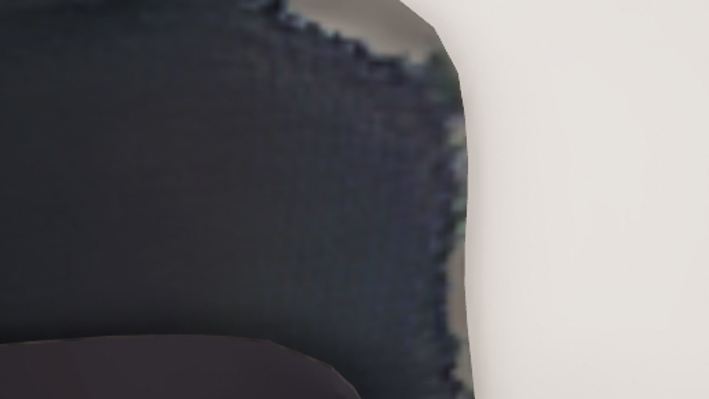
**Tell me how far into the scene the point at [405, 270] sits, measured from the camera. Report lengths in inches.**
5.8 inches

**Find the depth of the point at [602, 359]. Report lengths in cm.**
16.5 centimetres

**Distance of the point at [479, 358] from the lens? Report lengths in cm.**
16.6 centimetres

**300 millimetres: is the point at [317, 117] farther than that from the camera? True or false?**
False

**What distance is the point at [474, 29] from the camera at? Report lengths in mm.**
160 millimetres

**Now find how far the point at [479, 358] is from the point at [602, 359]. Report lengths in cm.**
2.6 centimetres

